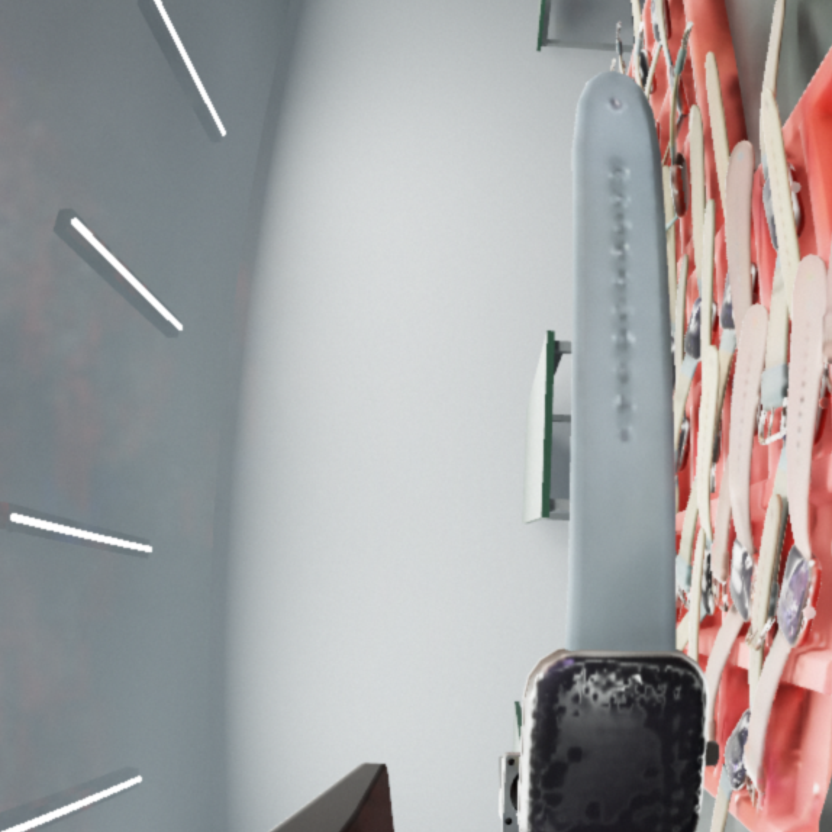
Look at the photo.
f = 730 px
shift to point the jaws at the cream watch located at x=787, y=252:
Right: 119 mm, up: 74 mm.
the watch located at x=631, y=715 L/R of the fingertips:
Right.
remaining stroke from the fingertips to the cream watch located at x=787, y=252:
257 mm.
TCP advance needed to reach the watch located at x=631, y=715:
47 mm.
